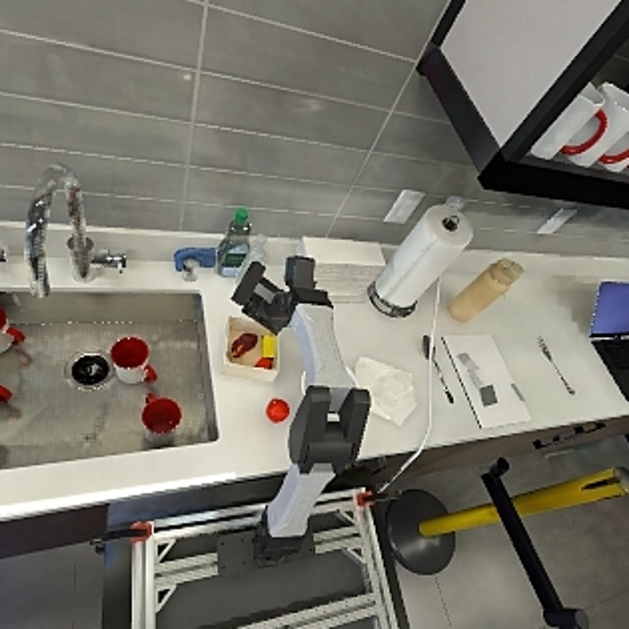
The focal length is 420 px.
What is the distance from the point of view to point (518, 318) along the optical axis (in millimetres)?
1500

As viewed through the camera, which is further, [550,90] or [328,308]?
[328,308]

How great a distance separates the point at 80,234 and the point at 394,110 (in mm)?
724

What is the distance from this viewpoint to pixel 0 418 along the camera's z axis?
0.940 metres

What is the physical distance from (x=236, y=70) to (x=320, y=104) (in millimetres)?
179

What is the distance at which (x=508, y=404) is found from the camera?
1.258 m

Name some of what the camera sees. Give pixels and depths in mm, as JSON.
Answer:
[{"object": "wooden box", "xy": [246, 362], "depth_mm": 1035}]

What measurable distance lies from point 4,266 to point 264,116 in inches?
27.22

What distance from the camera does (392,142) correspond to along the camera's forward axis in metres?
0.976

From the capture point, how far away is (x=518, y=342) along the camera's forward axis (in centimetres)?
143.1

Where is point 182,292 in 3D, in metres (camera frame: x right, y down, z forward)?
(-0.353, -0.058, 1.107)

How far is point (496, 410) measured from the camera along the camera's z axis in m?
1.229

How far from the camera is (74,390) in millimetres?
1031

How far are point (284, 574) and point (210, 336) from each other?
1.839 ft

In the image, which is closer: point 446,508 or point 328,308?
point 328,308

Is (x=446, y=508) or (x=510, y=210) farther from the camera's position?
(x=446, y=508)

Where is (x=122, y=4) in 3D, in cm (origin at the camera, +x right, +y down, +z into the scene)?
(-28.9, -46.4, 63.6)

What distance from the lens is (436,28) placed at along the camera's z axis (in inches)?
30.47
